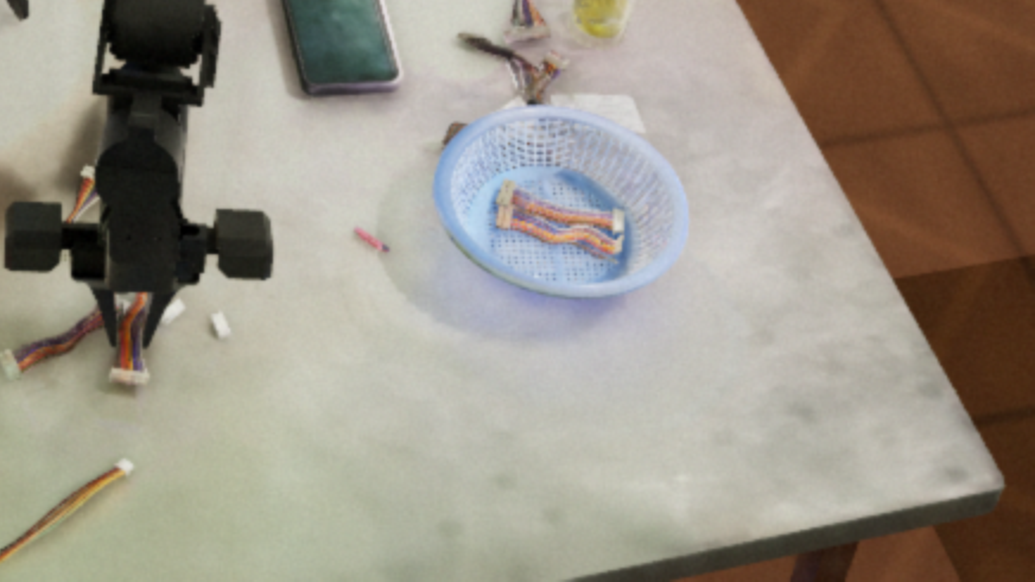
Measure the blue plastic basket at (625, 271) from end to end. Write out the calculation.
Real size ≈ 19.3 cm
Edge pixels: (435, 171), (688, 234)
Size in the image = √((688 - 435)² + (234 - 171)²) = 261 px
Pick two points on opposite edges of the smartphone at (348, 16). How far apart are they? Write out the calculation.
Real size ≈ 8.4 cm
Edge pixels: (287, 32), (384, 8)
Size in the image = √((384 - 287)² + (32 - 8)²) = 100 px
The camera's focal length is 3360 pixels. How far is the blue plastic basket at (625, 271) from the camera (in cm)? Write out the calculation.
Distance from the camera = focal length · real size / size in the image = 3360 · 19.3 / 261 = 248.5 cm
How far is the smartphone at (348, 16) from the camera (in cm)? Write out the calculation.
Distance from the camera = focal length · real size / size in the image = 3360 · 8.4 / 100 = 282.2 cm
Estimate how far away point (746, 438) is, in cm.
241.8
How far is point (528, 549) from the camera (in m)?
2.32
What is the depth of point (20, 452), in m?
2.33
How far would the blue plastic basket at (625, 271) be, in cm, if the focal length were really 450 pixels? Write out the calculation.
Distance from the camera = focal length · real size / size in the image = 450 · 19.3 / 261 = 33.3 cm
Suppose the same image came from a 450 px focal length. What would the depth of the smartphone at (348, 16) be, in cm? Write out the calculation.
Distance from the camera = focal length · real size / size in the image = 450 · 8.4 / 100 = 37.8 cm
